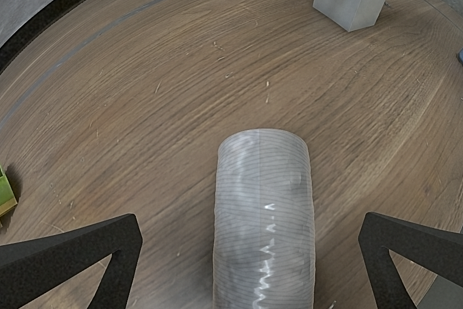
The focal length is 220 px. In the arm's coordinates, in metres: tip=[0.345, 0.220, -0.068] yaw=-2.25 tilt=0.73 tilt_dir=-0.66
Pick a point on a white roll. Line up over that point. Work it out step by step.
White roll: pixel (269, 167)
Going straight down, the gripper lands at: (252, 233)
Offset right in the image ≈ 0.007 m
Offset up in the image ≈ 0.028 m
Image right, in the arm's axes = (cos(yaw), sin(yaw)) = (cos(-2.25), sin(-2.25)) = (-0.628, -0.778)
Image up, in the arm's axes = (-sin(yaw), cos(yaw)) = (0.778, -0.628)
Move = offset right * image right + offset up * image up = 0.007 * (-0.628, -0.778) + 0.028 * (0.778, -0.628) = (0.017, -0.023) m
New position = tip + move = (0.345, 0.220) + (0.017, -0.023) = (0.362, 0.197) m
Length of the move = sqrt(0.017^2 + (-0.023)^2) = 0.029 m
Lined up before moving (within 0.02 m)? 0.029 >= 0.02, so no
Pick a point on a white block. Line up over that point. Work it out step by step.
White block: pixel (361, 9)
Going straight down, the gripper lands at: (252, 233)
Offset right in the image ≈ 0.130 m
Offset up in the image ≈ 0.222 m
Image right, in the arm's axes = (cos(yaw), sin(yaw)) = (cos(-2.25), sin(-2.25)) = (-0.628, -0.778)
Image up, in the arm's axes = (-sin(yaw), cos(yaw)) = (0.778, -0.628)
Move = offset right * image right + offset up * image up = 0.130 * (-0.628, -0.778) + 0.222 * (0.778, -0.628) = (0.091, -0.241) m
New position = tip + move = (0.345, 0.220) + (0.091, -0.241) = (0.436, -0.021) m
Length of the move = sqrt(0.091^2 + (-0.241)^2) = 0.258 m
Lined up before moving (within 0.02 m)? 0.258 >= 0.02, so no
